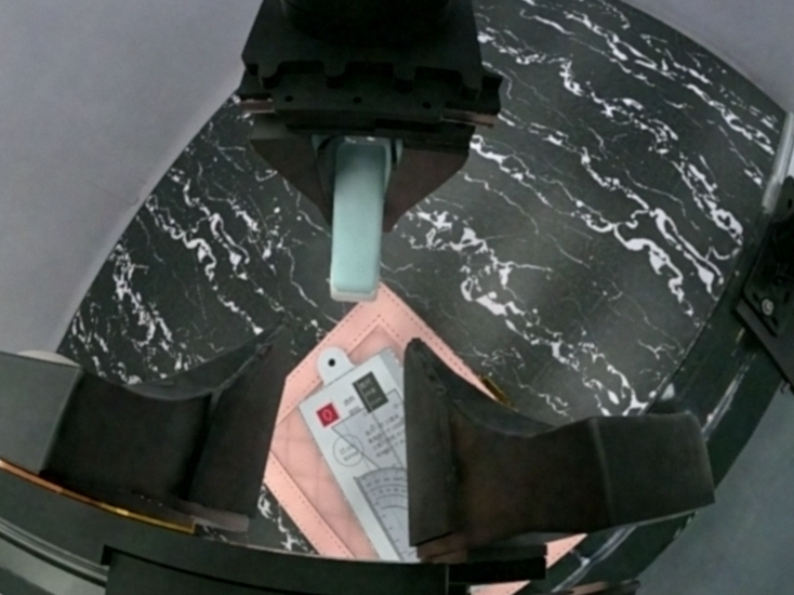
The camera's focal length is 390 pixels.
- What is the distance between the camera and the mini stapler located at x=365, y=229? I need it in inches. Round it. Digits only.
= 6
